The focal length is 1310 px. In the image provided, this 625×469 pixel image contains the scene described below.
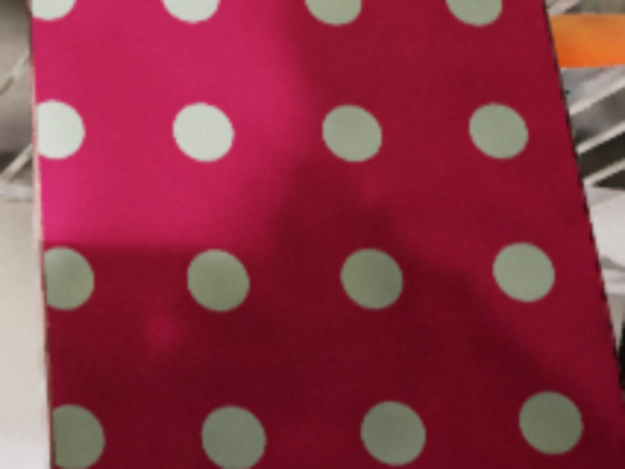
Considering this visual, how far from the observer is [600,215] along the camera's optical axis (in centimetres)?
55.5

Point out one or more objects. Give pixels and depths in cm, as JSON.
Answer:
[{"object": "pink box", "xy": [412, 253], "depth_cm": 15.9}]

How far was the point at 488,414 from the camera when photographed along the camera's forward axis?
15.5 centimetres

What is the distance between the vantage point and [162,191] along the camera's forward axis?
0.513 ft

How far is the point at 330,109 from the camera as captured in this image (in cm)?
16.3

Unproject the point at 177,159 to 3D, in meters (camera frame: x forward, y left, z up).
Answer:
(0.158, 0.016, 0.009)

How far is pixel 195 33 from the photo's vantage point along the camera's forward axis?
0.16 meters

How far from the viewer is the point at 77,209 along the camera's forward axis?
15.4 cm

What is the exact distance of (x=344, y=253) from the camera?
158mm

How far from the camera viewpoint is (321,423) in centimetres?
15.1

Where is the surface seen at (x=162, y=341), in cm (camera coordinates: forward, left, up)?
(15.1, 1.7, -1.2)
